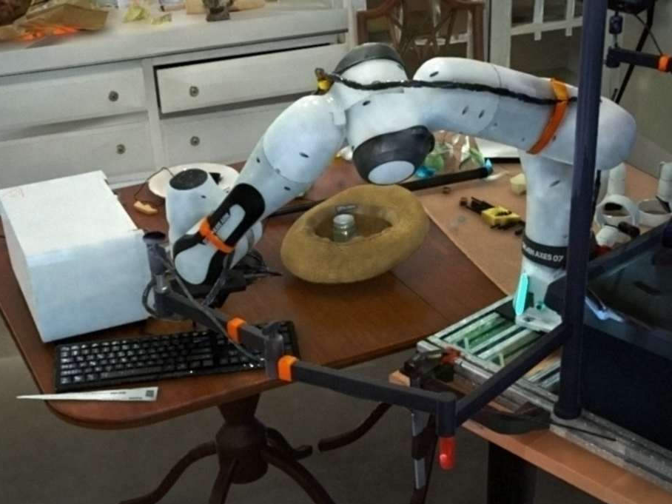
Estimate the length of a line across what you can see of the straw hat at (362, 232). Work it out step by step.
Physical size ≈ 31.4 cm
Edges: (287, 270), (421, 203)
Size in the image = √((421 − 287)² + (270 − 203)²) = 150 px
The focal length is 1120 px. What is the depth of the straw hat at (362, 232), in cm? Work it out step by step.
Distance = focal length × physical size / size in the image = 1120 × 31.4 / 150 = 234.5 cm
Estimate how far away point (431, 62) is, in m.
1.624
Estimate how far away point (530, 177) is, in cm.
182.9
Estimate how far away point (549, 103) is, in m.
1.664
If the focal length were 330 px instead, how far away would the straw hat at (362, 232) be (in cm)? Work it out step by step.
Distance = focal length × physical size / size in the image = 330 × 31.4 / 150 = 69.1 cm
